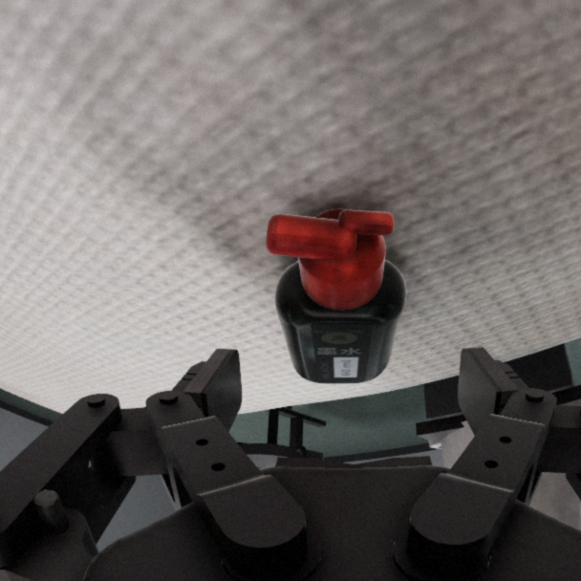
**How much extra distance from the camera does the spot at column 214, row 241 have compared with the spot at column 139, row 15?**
That's about 78 mm.

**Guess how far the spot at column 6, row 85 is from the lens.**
It's roughly 108 mm from the lens.

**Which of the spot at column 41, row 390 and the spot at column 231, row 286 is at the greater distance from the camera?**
The spot at column 41, row 390 lies farther out.

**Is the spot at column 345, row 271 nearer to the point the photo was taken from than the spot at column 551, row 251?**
Yep

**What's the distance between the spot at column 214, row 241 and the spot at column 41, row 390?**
Around 373 mm.

